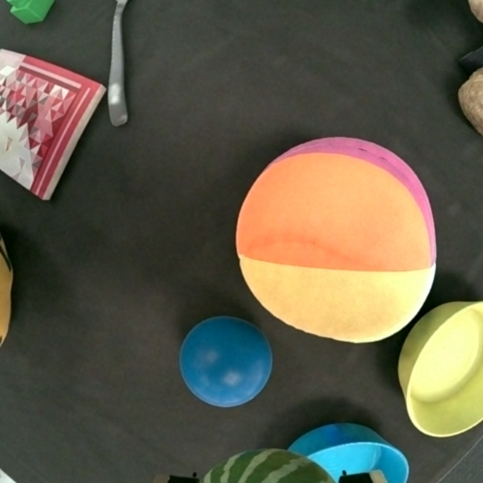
The yellow bowl at x=446, y=369 — depth in metres? Tell me briefly. -> Approximately 0.230 m.
Can you tell how far the multicoloured ball at x=341, y=302 is from the camera in metres? Tell me briefly. -> Roughly 0.118 m from the viewpoint.
From this photo, how wide is the blue ball at x=220, y=370 in metres? Tell me briefly. -> Something like 0.058 m.
